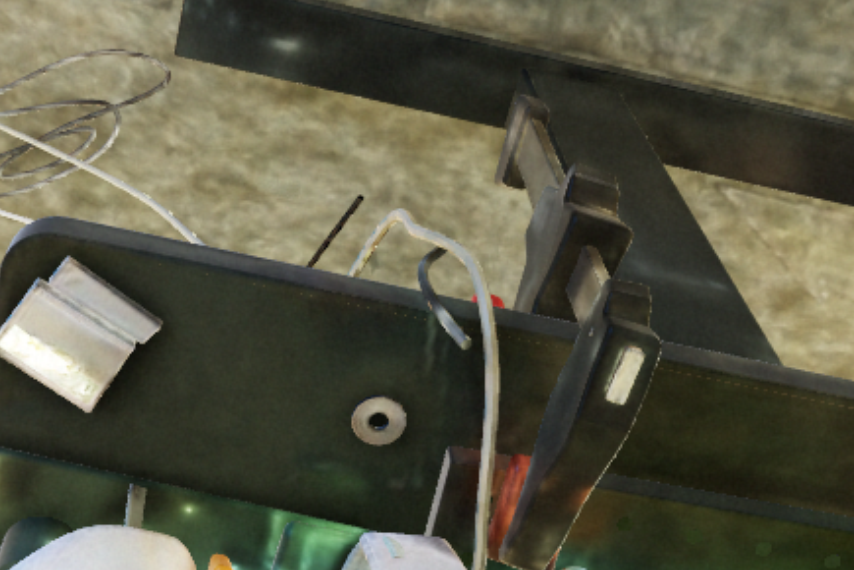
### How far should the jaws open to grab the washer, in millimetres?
To grasp the washer, the gripper must open about 19 mm.

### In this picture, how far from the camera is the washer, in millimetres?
From where the picture was taken, the washer is about 489 mm away.

